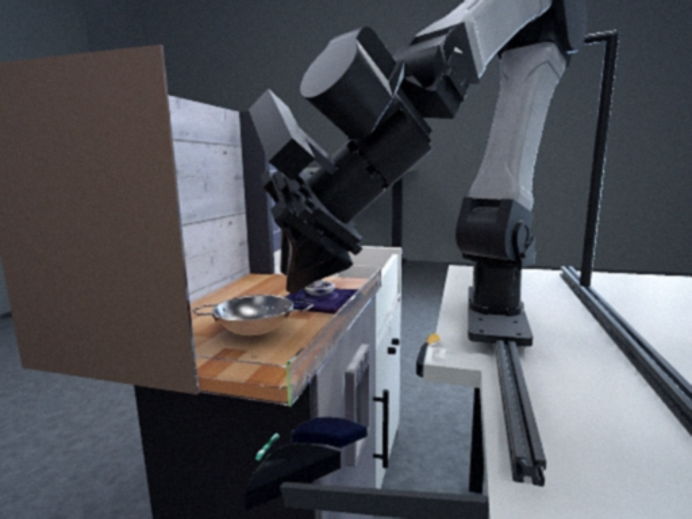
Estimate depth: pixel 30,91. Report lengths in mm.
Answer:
388 mm
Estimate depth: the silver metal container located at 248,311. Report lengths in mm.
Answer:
562 mm
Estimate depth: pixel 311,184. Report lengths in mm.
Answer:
382 mm
